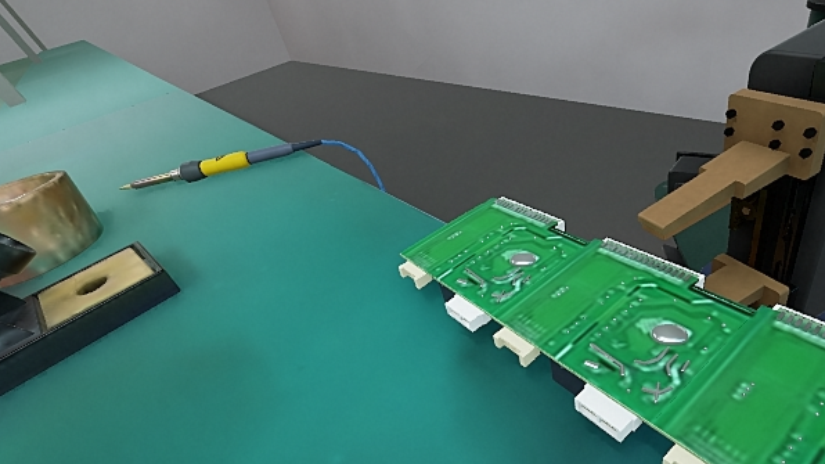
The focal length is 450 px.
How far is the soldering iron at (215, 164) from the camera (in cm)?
44.1
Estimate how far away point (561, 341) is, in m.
0.160
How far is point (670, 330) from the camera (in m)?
0.151
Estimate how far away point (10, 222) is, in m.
0.316
